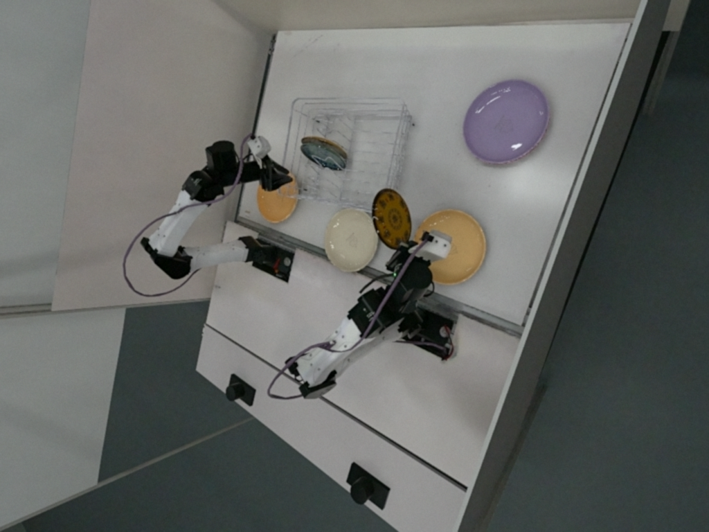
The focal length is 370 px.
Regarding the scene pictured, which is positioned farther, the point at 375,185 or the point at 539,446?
the point at 539,446

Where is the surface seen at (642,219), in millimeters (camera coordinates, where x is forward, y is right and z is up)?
(1388, 1075, 172)

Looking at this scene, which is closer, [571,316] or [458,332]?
[458,332]

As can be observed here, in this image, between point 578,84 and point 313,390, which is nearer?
point 313,390

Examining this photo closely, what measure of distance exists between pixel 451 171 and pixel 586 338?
0.988 meters

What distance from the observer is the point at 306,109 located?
50.58 inches

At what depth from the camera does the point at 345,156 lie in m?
1.158

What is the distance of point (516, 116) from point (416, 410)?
2.679ft

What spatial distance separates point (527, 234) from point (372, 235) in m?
0.432

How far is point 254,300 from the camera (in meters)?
1.427

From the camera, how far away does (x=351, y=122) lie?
1.181m

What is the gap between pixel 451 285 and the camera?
100.3 centimetres

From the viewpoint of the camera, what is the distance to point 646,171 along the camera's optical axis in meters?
1.381

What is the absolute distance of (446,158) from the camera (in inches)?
39.77

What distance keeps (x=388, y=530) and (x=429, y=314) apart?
5.254ft

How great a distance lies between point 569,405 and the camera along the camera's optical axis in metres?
1.519

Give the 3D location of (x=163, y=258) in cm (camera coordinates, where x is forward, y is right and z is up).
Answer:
(98.6, -50.8, 1.9)
